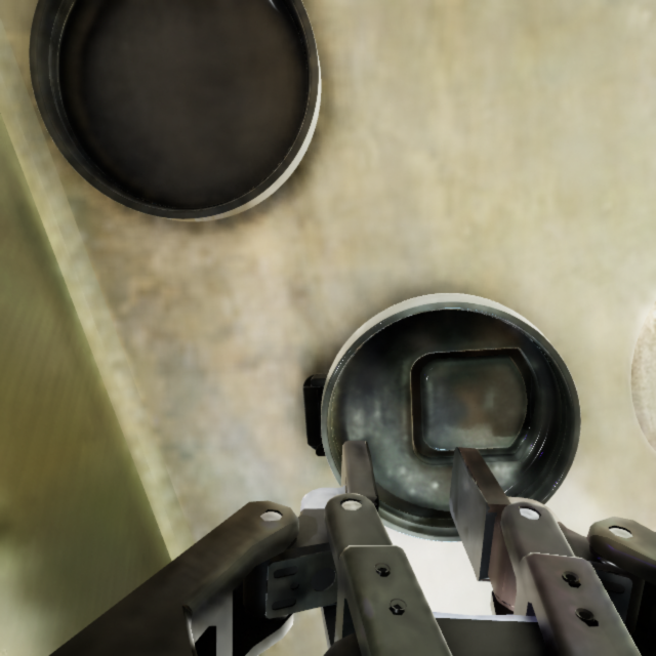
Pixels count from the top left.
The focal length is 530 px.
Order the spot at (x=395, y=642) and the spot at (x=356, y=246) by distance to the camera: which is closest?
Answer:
the spot at (x=395, y=642)
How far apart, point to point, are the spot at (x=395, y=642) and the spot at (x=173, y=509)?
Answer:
around 17.2 cm
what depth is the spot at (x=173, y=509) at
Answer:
around 22.8 cm
